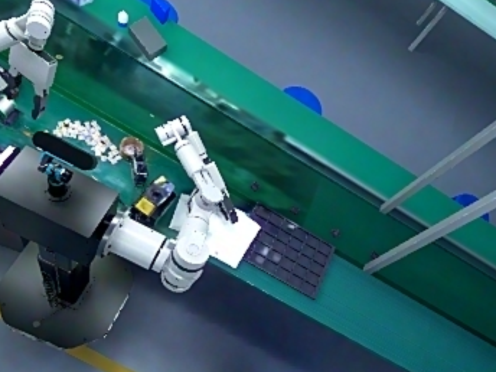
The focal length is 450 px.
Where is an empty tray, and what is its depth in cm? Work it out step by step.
Position in the image: (271, 242)
Edge pixels: (256, 234), (325, 273)
Apparent size = sqrt((325 - 256)^2 + (273 - 234)^2) = 79 px
Real size ≈ 37.4 cm
Distance = focal length * real size / apparent size = 450 * 37.4 / 79 = 213.0 cm
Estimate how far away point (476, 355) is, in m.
2.32
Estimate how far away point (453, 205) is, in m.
2.67
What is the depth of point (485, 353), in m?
2.34
